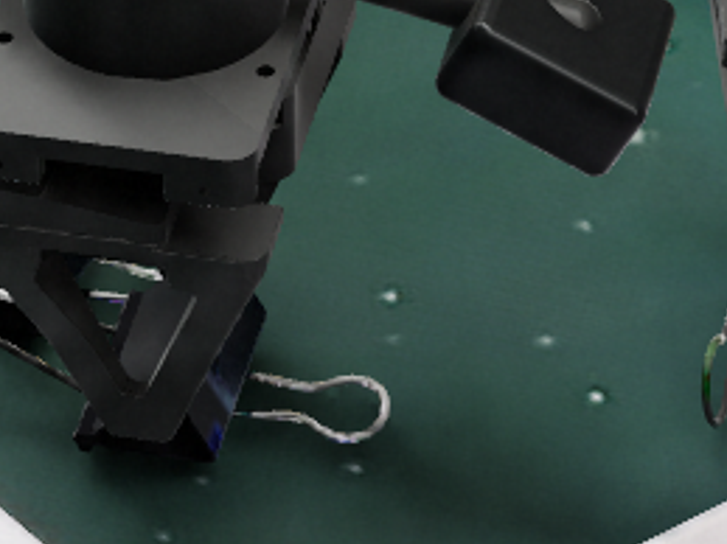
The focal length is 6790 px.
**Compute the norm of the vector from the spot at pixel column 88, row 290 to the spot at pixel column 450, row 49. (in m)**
0.16 meters.

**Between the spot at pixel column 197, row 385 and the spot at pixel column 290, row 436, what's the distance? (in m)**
0.05 meters.

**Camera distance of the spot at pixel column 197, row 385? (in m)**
1.48 meters.

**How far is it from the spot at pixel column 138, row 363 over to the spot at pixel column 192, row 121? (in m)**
0.10 meters.

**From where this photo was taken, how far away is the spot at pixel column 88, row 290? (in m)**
1.55 meters.

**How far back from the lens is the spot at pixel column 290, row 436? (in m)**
1.52 meters.

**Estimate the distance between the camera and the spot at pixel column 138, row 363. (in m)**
1.51 meters.

